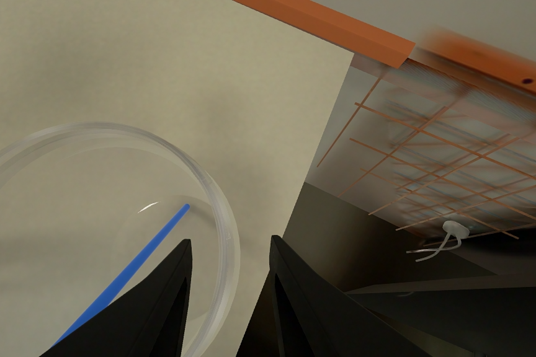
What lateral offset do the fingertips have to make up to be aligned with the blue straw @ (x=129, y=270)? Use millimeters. Left 62 millimeters.
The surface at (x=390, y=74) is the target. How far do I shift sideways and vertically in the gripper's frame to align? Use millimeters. Right 221 millimeters, up 24 millimeters.
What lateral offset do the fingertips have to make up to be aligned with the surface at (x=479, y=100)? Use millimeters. Right 324 millimeters.
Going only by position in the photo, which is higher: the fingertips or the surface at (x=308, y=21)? The surface at (x=308, y=21).
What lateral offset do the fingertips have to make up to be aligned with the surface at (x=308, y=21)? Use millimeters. Right 102 millimeters.
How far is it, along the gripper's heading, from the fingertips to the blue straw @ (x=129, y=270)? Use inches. 1.3 inches.
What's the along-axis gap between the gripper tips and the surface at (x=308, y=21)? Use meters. 0.325 meters.
